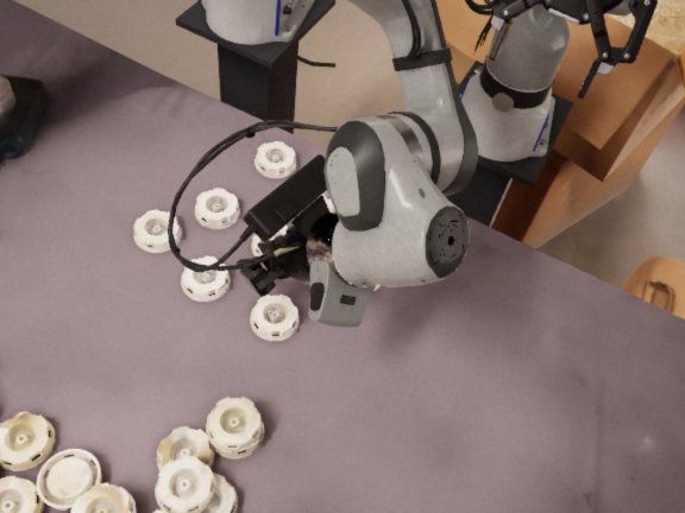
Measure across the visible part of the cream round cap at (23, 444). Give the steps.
Physical size ≈ 6.4 cm
Opposite edges: (23, 412), (23, 469)
Size in the image = 469 - 412 = 57 px
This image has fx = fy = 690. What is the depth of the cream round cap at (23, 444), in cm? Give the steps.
Distance = focal length * physical size / size in the image = 690 * 6.4 / 57 = 77.5 cm
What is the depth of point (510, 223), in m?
1.849
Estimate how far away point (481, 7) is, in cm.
79.3
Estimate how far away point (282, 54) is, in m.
1.225
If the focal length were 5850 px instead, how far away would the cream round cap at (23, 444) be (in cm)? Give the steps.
Distance = focal length * physical size / size in the image = 5850 * 6.4 / 57 = 656.8 cm
